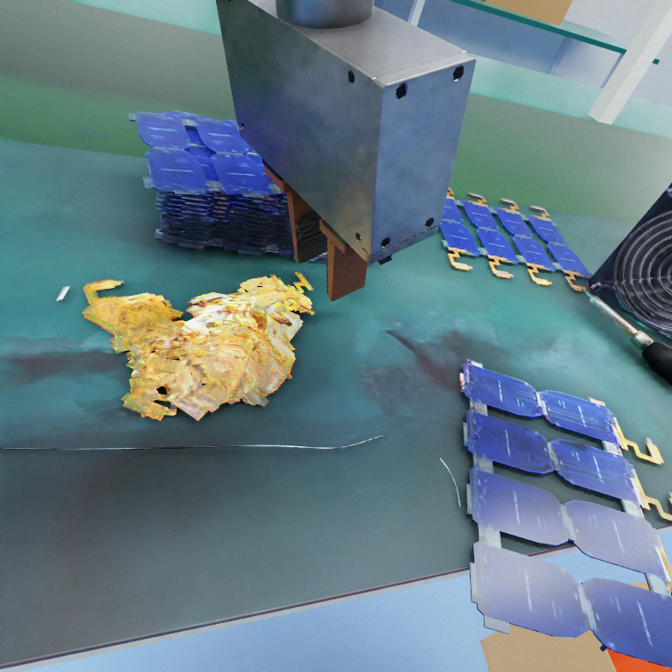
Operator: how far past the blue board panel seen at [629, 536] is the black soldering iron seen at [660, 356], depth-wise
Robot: I'd say 114 millimeters.
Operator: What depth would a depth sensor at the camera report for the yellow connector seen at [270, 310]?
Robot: It's about 295 millimeters away.
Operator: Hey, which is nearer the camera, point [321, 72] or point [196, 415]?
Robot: Point [321, 72] is closest.
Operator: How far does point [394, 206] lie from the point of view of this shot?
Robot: 203 millimeters, roughly.
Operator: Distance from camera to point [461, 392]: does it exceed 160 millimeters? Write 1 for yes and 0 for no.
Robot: 1
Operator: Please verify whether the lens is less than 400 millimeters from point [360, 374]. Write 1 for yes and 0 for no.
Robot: 1
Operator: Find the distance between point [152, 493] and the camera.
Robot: Estimated at 208 millimeters.
